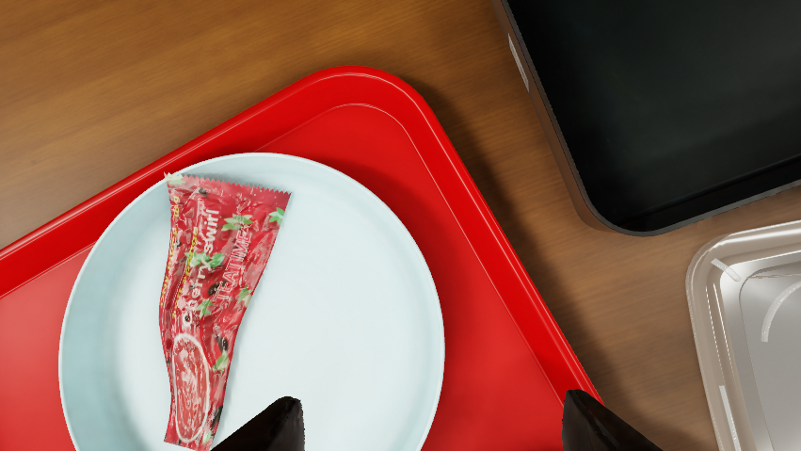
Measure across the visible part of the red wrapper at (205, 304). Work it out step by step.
True size: about 13.4 cm
Endpoints: (181, 446), (227, 181)
Size in the image = sqrt((227 - 181)^2 + (446 - 181)^2) = 269 px
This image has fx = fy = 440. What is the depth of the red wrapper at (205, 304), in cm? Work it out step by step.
Depth = focal length * true size / size in the image = 440 * 13.4 / 269 = 21.9 cm
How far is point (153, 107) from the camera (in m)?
0.25
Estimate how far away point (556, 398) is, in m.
0.21
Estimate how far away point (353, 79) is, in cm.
22.4
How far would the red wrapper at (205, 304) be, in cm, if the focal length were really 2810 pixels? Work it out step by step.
Depth = focal length * true size / size in the image = 2810 * 13.4 / 269 = 140.0 cm
